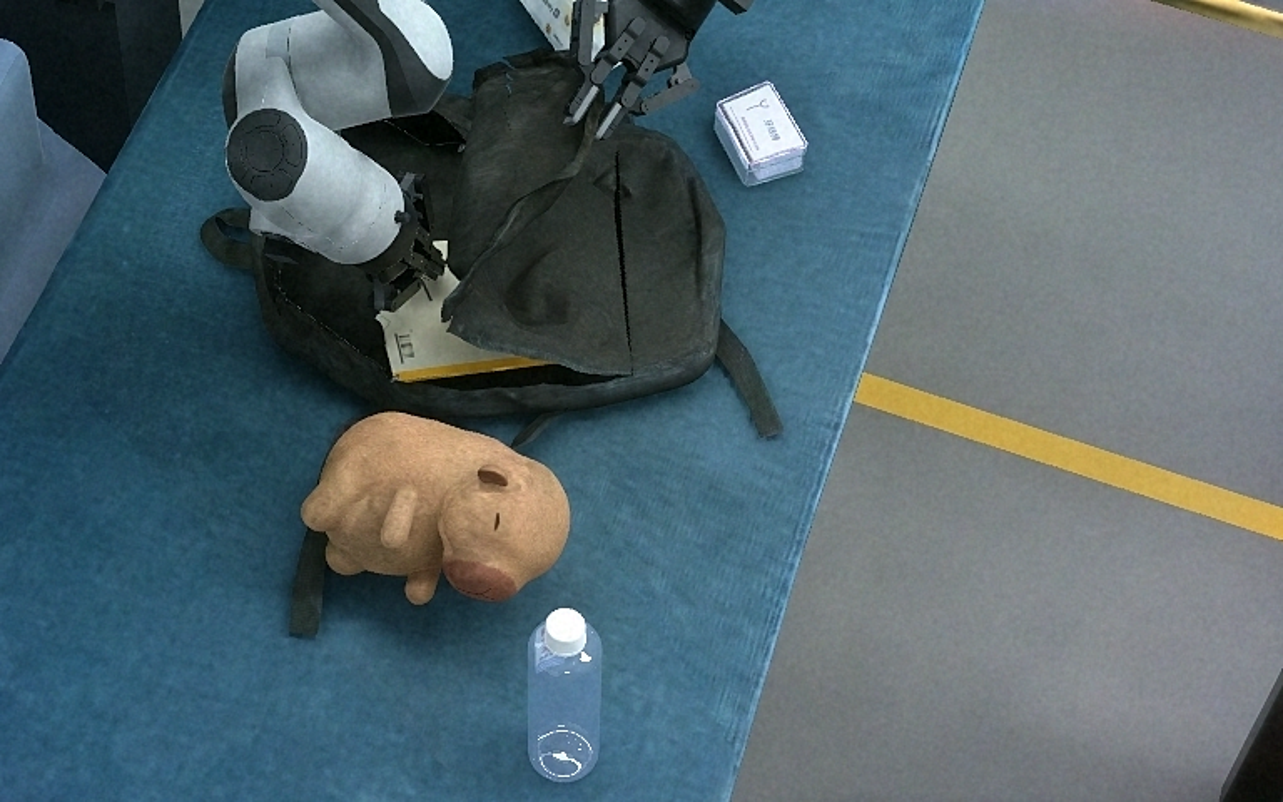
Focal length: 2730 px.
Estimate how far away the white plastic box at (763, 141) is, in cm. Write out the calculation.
Real size ≈ 9.1 cm
Endpoints: (738, 93), (782, 176)
Apparent size = sqrt((782 - 738)^2 + (176 - 93)^2) = 94 px
Depth = focal length * real size / apparent size = 2730 * 9.1 / 94 = 264.3 cm
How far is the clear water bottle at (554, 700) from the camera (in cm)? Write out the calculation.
Real size ≈ 5.7 cm
Endpoints: (527, 700), (600, 700)
Apparent size = 600 - 527 = 73 px
Depth = focal length * real size / apparent size = 2730 * 5.7 / 73 = 213.2 cm
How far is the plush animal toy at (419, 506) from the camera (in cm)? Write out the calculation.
Real size ≈ 20.4 cm
Endpoints: (322, 468), (554, 561)
Apparent size = sqrt((554 - 322)^2 + (561 - 468)^2) = 250 px
Depth = focal length * real size / apparent size = 2730 * 20.4 / 250 = 222.8 cm
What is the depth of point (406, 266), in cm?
236.5
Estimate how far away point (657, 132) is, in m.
2.54
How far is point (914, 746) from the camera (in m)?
3.12
